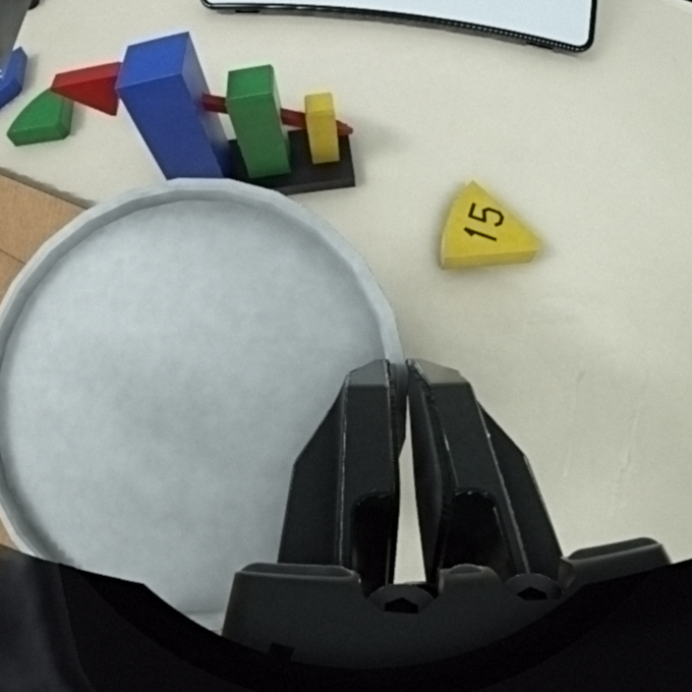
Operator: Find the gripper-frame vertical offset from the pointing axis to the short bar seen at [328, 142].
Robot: Up by 3.5 centimeters.
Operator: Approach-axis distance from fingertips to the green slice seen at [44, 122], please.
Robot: ~19.2 centimeters.
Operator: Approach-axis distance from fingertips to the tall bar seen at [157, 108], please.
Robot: ~10.5 centimeters.
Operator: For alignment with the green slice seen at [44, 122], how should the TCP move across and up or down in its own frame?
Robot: Left by 22.4 centimeters, up by 5.8 centimeters.
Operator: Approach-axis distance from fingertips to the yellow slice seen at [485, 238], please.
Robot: ~11.7 centimeters.
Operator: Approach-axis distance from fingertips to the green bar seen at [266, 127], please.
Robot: ~13.1 centimeters.
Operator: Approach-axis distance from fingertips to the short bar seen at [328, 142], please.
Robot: ~15.1 centimeters.
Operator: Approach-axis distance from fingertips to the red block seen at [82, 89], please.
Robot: ~10.0 centimeters.
